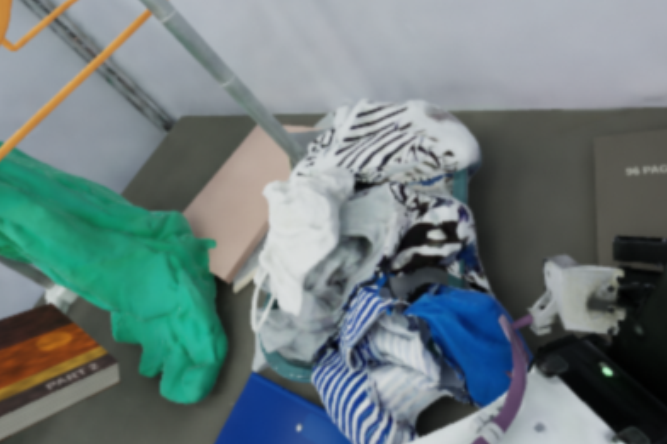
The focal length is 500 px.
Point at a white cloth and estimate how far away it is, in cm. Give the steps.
Pixel: (295, 233)
Edges: (295, 316), (309, 175)
Size in the image = √((309 − 295)² + (316 − 175)²) = 142 px
True size ≈ 15.1 cm
Depth = focal length × true size / size in the image = 500 × 15.1 / 142 = 53.2 cm
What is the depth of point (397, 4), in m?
0.699
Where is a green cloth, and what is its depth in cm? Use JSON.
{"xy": [140, 256], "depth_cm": 74.0}
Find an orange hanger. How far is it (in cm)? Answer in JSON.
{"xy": [0, 5], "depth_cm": 50.4}
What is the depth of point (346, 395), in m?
0.485
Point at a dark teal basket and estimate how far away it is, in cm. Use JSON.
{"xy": [290, 366], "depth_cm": 53.6}
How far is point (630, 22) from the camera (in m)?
0.584
